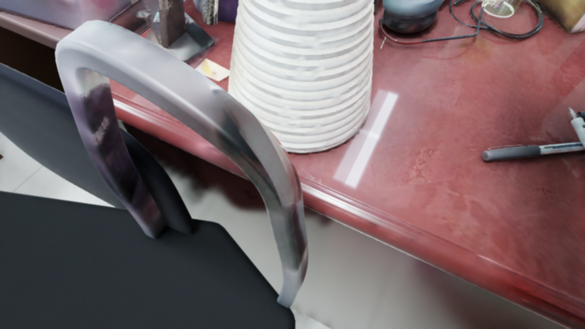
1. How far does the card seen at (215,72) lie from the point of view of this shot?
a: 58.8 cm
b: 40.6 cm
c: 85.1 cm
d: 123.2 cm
b
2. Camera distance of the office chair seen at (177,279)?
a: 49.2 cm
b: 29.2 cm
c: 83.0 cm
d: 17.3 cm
a
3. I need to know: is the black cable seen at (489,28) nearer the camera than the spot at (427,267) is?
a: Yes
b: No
b
